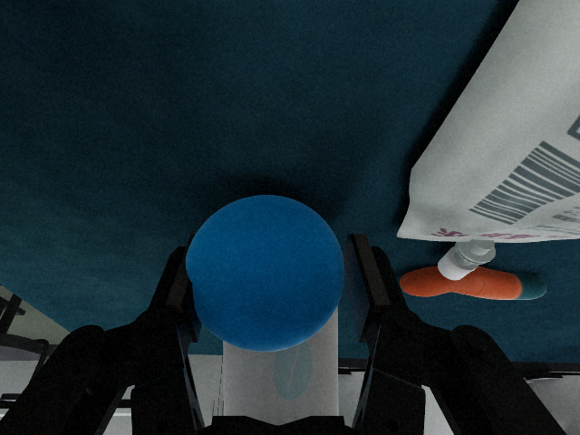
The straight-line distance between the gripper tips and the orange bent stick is 16.9 centimeters.
